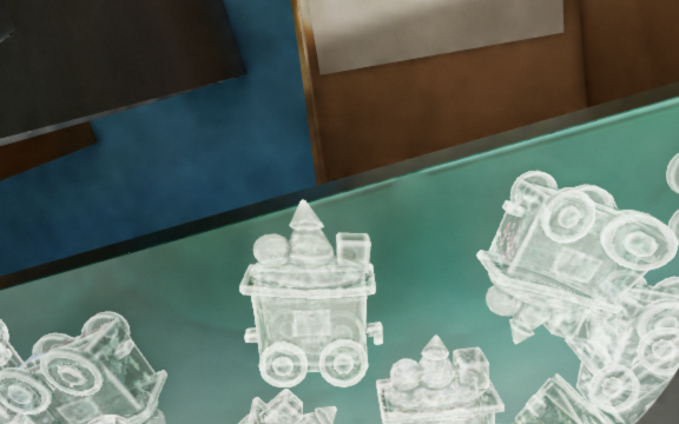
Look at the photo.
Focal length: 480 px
nearer to lens (the toy train wagon at pixel (331, 328) / the spot at pixel (416, 132)):
the toy train wagon at pixel (331, 328)
the spot at pixel (566, 34) camera depth:
68.8 cm
the spot at pixel (534, 86) distance from lens:
70.9 cm
